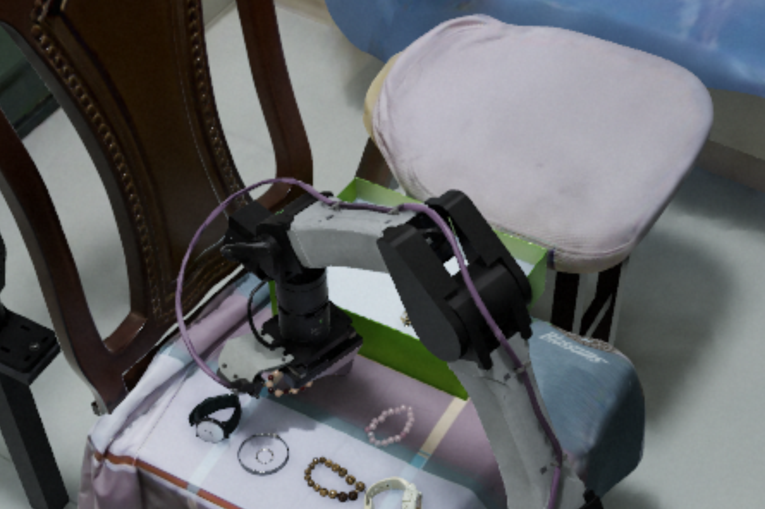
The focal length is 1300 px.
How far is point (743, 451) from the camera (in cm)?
194.8
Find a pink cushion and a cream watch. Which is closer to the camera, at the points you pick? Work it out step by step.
Pink cushion: at (523, 114), depth ≈ 171.5 cm
Cream watch: at (415, 497), depth ≈ 139.4 cm
Depths: 139.4 < 171.5
Closer to the camera: cream watch
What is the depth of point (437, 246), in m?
1.15
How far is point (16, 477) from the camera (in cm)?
201.5
